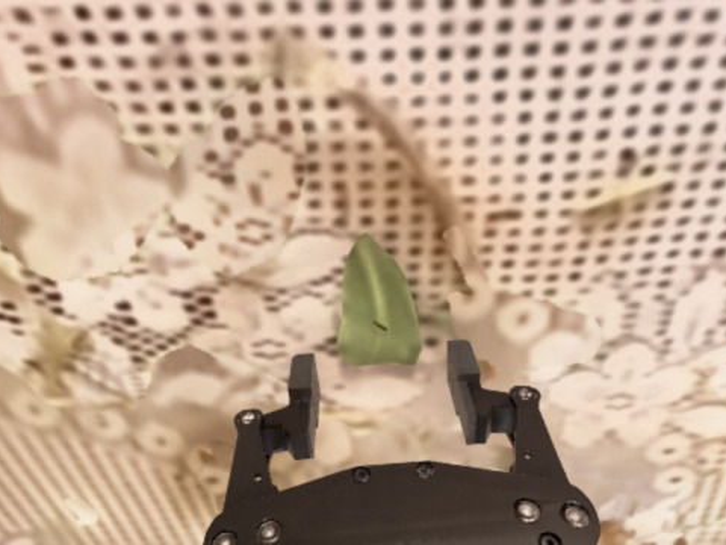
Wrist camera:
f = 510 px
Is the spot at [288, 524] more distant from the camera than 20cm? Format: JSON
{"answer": false}
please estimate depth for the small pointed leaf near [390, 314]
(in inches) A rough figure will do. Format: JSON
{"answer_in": 8}
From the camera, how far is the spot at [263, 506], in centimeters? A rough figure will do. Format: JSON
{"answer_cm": 12}
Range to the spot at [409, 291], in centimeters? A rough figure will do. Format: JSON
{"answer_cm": 18}
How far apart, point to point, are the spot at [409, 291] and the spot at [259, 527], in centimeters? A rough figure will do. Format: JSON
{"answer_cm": 9}
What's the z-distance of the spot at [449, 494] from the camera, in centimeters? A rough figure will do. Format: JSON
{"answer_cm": 12}
